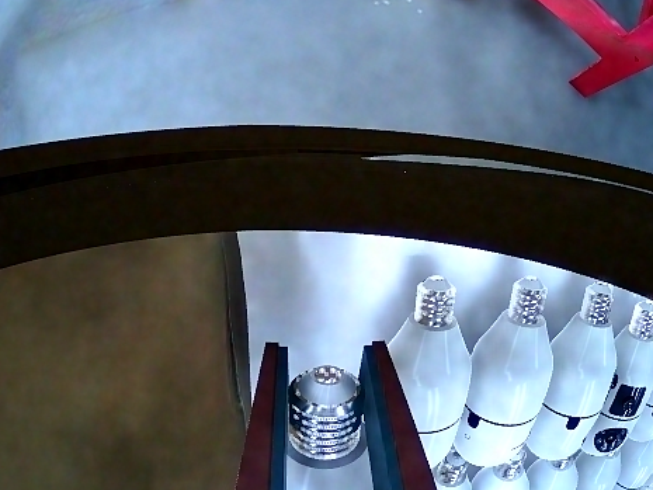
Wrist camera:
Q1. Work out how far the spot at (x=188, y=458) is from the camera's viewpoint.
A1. Estimated at 179 millimeters.

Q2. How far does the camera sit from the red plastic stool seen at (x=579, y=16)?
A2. Close to 295 millimeters.

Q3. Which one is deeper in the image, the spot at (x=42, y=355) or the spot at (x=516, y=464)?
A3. The farther one is the spot at (x=516, y=464).

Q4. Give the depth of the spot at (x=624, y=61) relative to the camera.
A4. Approximately 303 millimeters.

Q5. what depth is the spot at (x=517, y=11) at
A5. Looks like 425 millimeters.

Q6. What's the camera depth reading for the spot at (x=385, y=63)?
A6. Roughly 474 millimeters.

